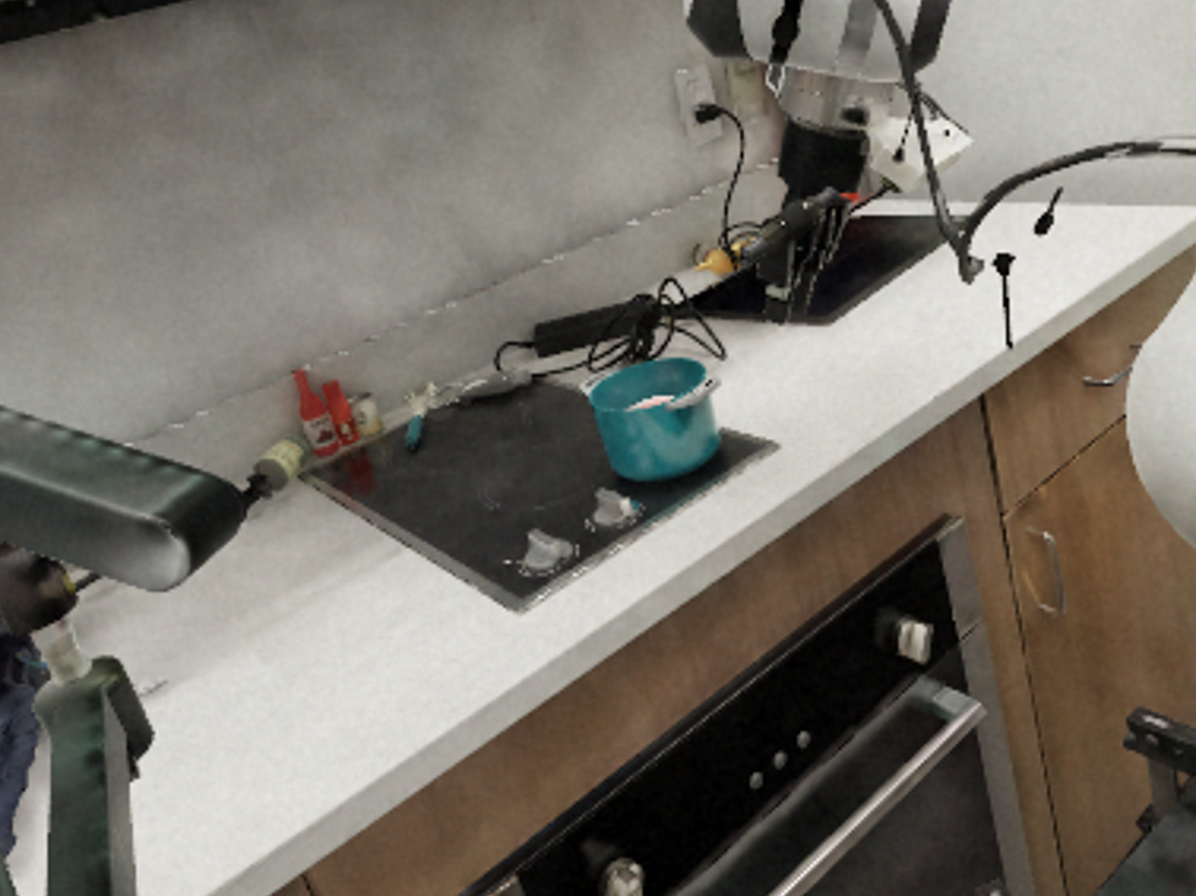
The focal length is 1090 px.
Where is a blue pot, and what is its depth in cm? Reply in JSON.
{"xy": [678, 441], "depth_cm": 98.9}
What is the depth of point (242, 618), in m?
0.975
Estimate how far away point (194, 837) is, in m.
0.714
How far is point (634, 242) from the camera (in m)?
1.581
